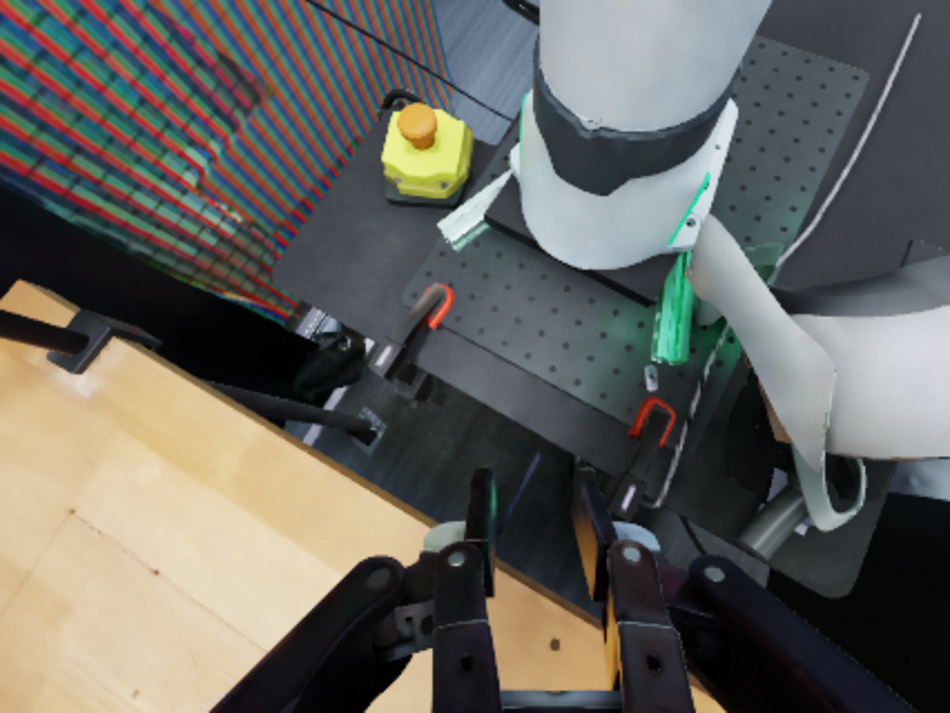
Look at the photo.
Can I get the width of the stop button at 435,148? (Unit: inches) 3.5 in
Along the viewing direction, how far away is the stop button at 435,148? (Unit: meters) 0.401 m
